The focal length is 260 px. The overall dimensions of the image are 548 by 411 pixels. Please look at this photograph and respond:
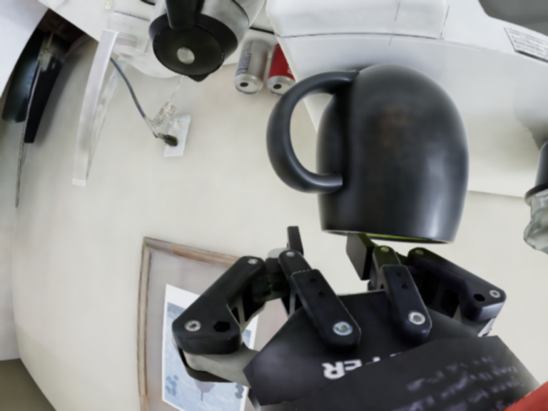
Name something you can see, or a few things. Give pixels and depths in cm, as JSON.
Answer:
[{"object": "silver soda can", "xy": [249, 78], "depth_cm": 49.2}, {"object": "black mug", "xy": [388, 163], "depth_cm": 11.1}]

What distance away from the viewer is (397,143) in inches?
4.29

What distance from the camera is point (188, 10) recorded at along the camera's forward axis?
205 mm

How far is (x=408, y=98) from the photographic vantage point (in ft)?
0.358

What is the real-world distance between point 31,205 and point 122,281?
106.2 centimetres

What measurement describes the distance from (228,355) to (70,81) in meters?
1.758

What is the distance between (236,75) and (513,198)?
2.072ft

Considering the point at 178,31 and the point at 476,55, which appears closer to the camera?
the point at 476,55

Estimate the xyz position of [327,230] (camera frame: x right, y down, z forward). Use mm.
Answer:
(31, 14, 143)

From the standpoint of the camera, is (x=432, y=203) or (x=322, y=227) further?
(x=322, y=227)

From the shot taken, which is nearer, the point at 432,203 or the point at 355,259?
the point at 432,203

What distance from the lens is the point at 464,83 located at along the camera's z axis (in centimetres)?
13.1

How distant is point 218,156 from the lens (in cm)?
58.5

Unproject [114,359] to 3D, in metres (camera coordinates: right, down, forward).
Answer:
(-0.525, 0.506, 0.627)

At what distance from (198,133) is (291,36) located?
535mm

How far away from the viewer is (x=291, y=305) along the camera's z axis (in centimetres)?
10.5

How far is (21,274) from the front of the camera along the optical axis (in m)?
1.027

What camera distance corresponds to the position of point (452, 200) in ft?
0.353
